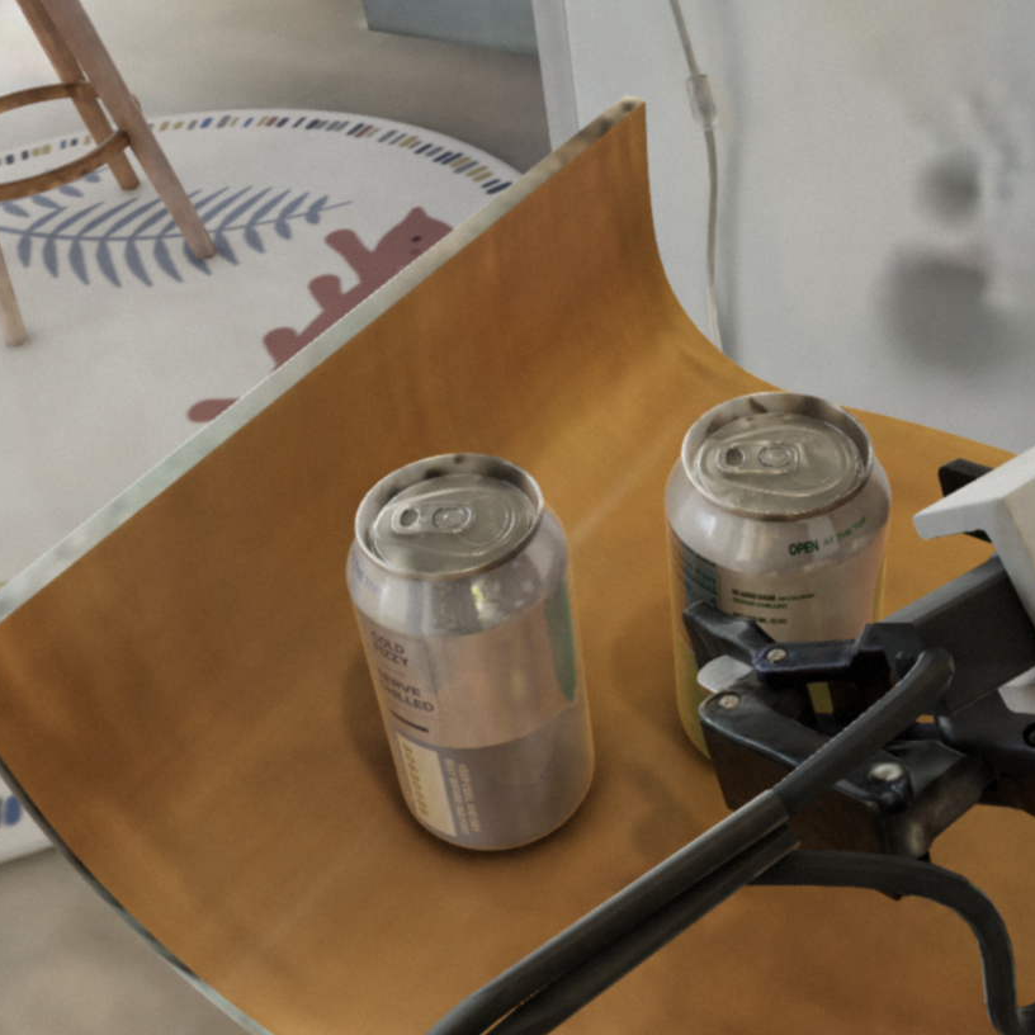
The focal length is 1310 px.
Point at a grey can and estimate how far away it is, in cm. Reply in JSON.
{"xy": [480, 631], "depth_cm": 36.0}
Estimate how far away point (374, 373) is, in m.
0.454
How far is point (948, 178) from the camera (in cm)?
82.1
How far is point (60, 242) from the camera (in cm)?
201.3
